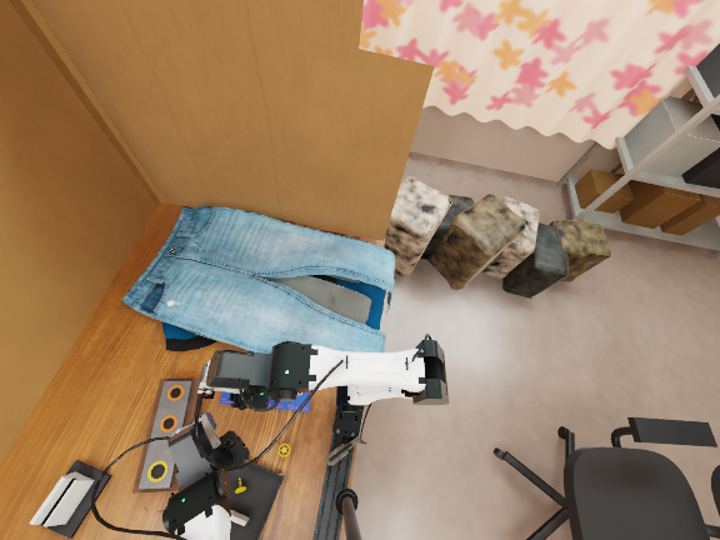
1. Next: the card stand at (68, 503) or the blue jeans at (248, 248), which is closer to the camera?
Looks like the card stand.
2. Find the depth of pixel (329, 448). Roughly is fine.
Close to 0.83 metres.
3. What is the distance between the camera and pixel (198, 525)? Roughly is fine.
0.46 metres, roughly.
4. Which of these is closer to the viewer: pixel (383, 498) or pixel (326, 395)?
Pixel (326, 395), it seems.
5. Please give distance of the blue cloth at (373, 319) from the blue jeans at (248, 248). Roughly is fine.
~0.45 metres
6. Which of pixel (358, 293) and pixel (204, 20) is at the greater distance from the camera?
My answer is pixel (358, 293).
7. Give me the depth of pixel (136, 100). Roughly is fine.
It's about 0.76 metres away.
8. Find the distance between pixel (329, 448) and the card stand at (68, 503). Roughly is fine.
approx 0.56 metres
